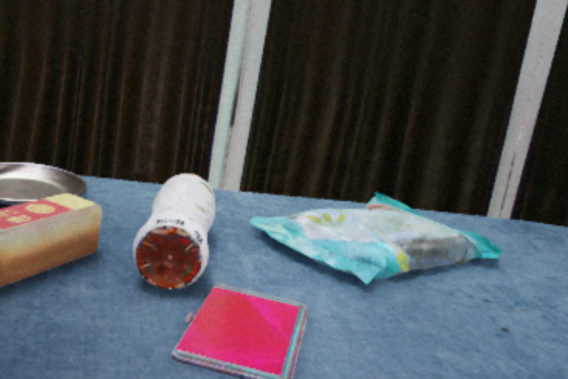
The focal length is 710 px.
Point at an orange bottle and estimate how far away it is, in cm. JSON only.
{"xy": [65, 220], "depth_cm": 58.8}
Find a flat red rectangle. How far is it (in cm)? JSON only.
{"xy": [276, 330], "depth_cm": 52.8}
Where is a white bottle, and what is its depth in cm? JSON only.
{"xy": [174, 234], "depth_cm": 56.5}
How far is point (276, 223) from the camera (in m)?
0.738
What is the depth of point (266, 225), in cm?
73.6
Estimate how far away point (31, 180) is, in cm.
82.4
